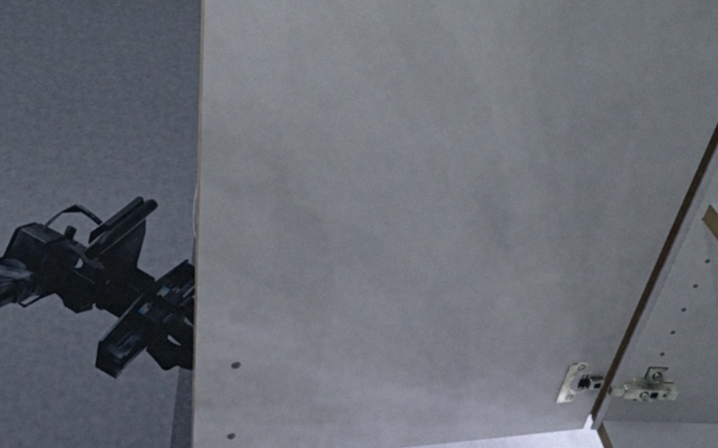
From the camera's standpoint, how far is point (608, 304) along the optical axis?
0.830 meters

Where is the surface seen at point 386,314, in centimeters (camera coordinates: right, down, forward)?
(2.5, 8.5, 76.3)

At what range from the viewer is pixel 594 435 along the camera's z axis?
1385 mm

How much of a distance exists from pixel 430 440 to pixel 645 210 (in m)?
0.339

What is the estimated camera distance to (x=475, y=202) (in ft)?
2.320

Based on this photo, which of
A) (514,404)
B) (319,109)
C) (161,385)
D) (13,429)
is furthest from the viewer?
(161,385)

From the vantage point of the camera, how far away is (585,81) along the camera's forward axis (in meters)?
0.659

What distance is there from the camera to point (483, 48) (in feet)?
2.028

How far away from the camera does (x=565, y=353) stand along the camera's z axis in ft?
2.820

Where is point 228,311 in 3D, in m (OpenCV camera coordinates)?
(-0.116, 0.077, 0.713)

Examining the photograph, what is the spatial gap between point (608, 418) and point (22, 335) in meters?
2.106

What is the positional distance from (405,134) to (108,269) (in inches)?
13.25

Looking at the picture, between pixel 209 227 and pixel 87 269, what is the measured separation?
217 millimetres

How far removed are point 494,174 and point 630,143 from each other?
124 mm

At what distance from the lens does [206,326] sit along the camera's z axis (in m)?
0.718

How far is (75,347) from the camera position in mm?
2537

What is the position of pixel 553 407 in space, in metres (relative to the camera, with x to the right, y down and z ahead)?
(0.217, 0.204, 0.911)

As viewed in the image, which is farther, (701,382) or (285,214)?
(701,382)

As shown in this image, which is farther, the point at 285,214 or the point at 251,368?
the point at 251,368

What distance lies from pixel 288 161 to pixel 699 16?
1.130 feet

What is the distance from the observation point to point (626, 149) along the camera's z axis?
2.338 feet

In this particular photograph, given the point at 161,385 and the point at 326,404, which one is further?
the point at 161,385

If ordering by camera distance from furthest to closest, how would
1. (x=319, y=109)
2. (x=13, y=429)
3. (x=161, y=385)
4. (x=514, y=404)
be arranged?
(x=161, y=385)
(x=13, y=429)
(x=514, y=404)
(x=319, y=109)
